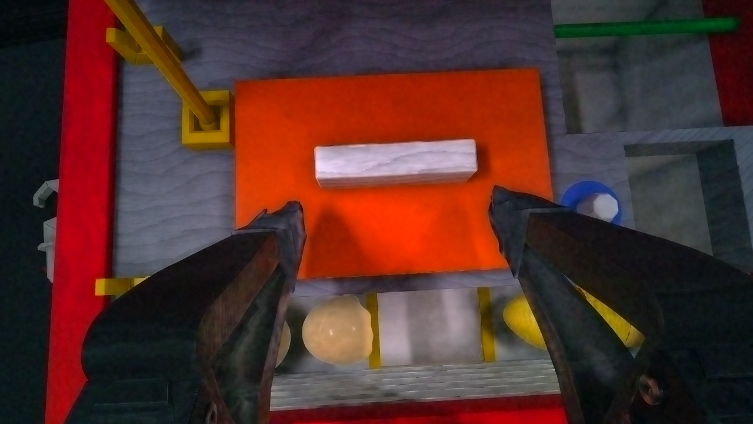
1. Is the separation between the surface at x=564, y=148 and the tool tip below 0.2 m? (yes/no)
yes
2. Is the gripper lined up with the surface at x=184, y=52 to within 0.044 m? (yes/no)
no
3. distance from fingertips to the thin rod at x=207, y=118 (m)? Roughly is fine.
0.09
4. So how far away from us is the surface at x=184, y=52 in this picture (m)? Roughly is fine.
0.19
5. What's the forward offset of the surface at x=2, y=390 from the fingertips along the tool axis (m)? Roughly is fine.
0.08
6. Does reaching the surface at x=2, y=390 mean moving the hand left or right?
left
